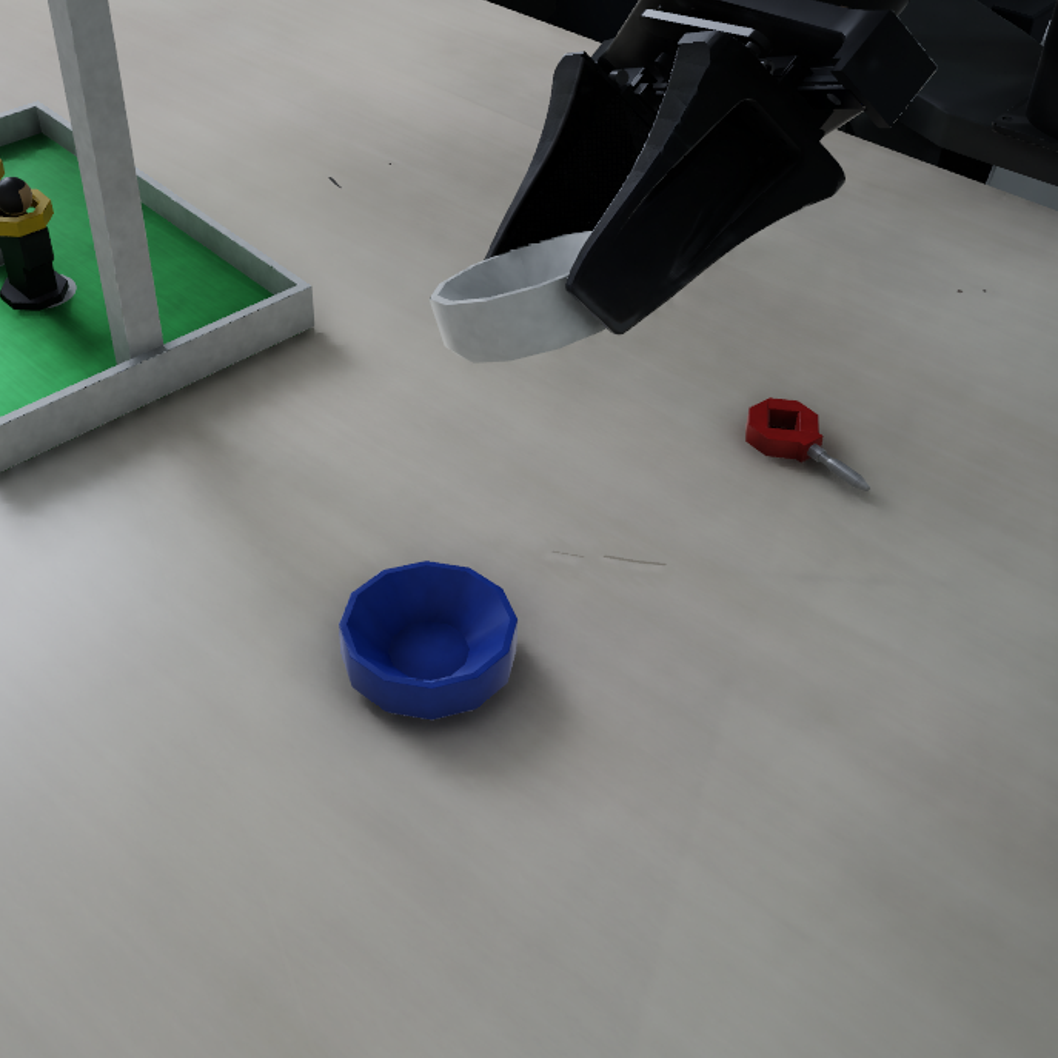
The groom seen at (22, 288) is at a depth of 638 millimeters.
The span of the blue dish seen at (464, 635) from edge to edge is 60 millimeters.
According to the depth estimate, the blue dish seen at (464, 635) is 496 millimeters from the camera.
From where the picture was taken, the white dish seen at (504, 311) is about 392 millimeters away.
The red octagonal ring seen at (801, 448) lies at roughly 571 millimeters from the camera.
